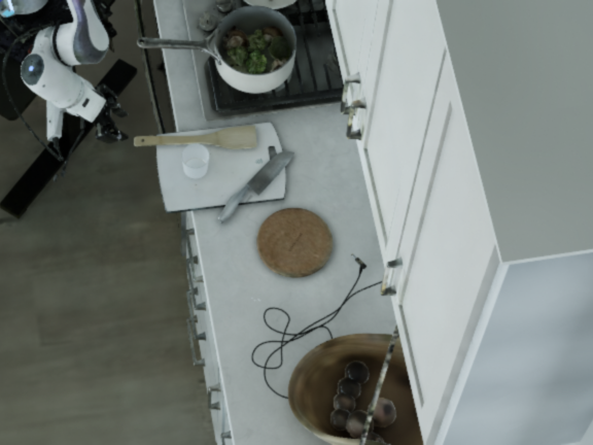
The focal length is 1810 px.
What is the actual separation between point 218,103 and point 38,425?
1.206 meters

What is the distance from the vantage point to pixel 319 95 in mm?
4469

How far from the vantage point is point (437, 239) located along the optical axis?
319.6 cm

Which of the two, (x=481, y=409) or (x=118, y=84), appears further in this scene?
(x=118, y=84)

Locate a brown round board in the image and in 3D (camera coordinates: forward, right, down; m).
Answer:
[295, 252], at (4.317, -0.001, 0.073)

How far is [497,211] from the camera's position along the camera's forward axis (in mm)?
2675

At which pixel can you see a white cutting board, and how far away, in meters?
[215, 186], 4.385 meters

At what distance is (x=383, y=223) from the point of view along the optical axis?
371.5 cm

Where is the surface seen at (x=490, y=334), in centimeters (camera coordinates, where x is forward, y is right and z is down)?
(299.1, 32.1, 18.5)

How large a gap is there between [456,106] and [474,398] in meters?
0.654

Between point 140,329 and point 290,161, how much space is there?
102.0 centimetres

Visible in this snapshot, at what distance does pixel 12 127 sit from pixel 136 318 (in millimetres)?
741

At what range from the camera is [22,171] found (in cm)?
544.0

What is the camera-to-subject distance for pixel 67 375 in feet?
16.934

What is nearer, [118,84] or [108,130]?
[108,130]

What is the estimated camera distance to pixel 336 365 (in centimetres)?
419.2

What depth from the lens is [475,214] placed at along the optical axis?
9.409 feet

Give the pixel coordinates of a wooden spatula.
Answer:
(235,133)

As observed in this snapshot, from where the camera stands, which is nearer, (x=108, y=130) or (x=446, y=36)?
(x=446, y=36)

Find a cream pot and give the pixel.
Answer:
[262,20]

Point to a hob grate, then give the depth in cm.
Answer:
(313, 18), 456.8 cm

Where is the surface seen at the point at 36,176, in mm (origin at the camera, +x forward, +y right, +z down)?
(5356, -770, -136)

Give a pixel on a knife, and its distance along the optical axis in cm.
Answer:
(281, 160), 442.3 cm
